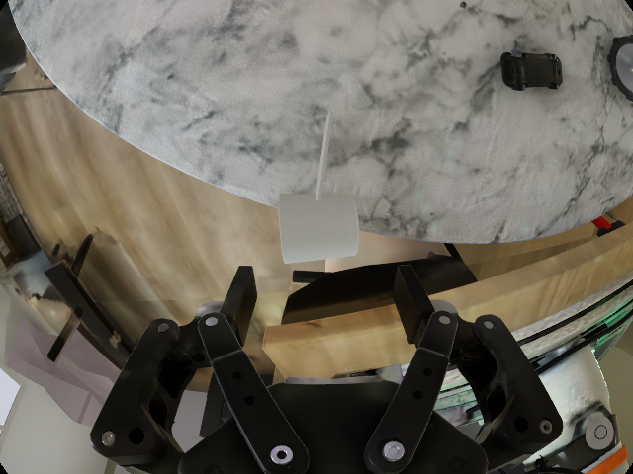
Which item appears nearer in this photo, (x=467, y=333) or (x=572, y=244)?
(x=467, y=333)

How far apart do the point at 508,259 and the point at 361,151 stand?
1.42 m

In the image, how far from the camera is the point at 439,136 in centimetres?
17.0

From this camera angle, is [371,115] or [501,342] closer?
[501,342]

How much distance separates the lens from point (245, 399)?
6.1cm

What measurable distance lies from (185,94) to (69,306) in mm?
1355

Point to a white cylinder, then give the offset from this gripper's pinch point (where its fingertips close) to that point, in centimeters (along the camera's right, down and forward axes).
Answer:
(303,222), offset (-1.3, -2.8, 2.2)

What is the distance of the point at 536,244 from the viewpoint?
43.88 inches

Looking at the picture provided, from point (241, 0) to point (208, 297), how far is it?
55.79 inches

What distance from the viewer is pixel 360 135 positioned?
172 mm

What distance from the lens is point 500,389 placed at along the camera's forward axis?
7.2 centimetres

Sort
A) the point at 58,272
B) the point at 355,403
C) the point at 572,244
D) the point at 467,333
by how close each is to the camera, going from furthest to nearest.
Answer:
the point at 572,244, the point at 58,272, the point at 467,333, the point at 355,403

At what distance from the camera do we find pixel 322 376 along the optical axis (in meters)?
0.24

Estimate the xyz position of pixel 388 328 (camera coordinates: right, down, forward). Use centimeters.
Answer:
(5.7, 7.3, 20.1)

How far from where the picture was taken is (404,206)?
0.670 ft

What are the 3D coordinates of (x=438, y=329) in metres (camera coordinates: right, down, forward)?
(0.044, 0.034, 0.087)

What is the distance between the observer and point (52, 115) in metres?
0.72

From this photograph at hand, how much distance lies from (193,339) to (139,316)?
1.89 m
